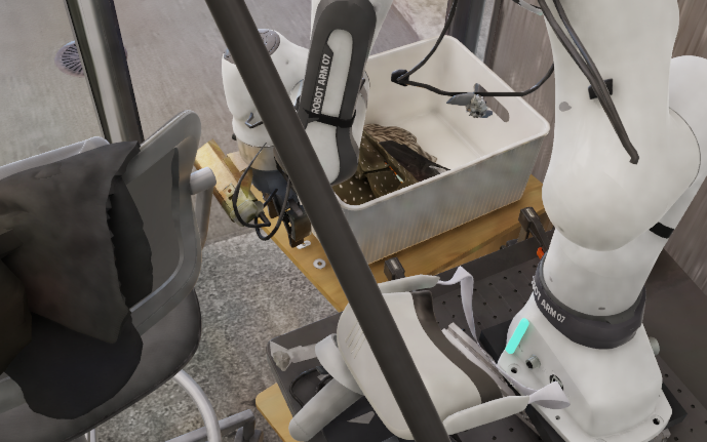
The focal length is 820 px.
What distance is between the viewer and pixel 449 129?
1.510m

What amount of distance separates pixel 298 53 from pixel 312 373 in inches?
15.67

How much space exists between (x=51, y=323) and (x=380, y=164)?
2.101 ft

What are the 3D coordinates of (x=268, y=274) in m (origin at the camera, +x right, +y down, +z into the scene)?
(-0.220, 0.139, 2.122)

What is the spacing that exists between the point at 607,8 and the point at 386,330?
15.23 inches

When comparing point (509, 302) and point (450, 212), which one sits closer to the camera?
point (509, 302)

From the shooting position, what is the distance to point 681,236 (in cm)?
146.9

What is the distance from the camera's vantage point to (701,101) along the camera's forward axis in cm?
75.1

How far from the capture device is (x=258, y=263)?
2.147 meters

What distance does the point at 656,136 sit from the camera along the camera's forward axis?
69.2 cm

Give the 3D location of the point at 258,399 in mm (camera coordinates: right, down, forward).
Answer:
(-217, 407, 1853)

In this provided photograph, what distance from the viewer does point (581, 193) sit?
0.695 meters

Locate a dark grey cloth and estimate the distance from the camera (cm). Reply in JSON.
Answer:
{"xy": [68, 288], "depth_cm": 69.5}

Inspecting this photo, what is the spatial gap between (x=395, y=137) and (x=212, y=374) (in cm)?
81.4

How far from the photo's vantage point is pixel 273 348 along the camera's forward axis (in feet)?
3.485

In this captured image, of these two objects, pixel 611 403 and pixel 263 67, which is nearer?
pixel 263 67

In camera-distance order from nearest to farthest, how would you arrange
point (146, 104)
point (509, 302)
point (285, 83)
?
point (285, 83) < point (509, 302) < point (146, 104)

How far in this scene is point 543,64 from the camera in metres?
1.826
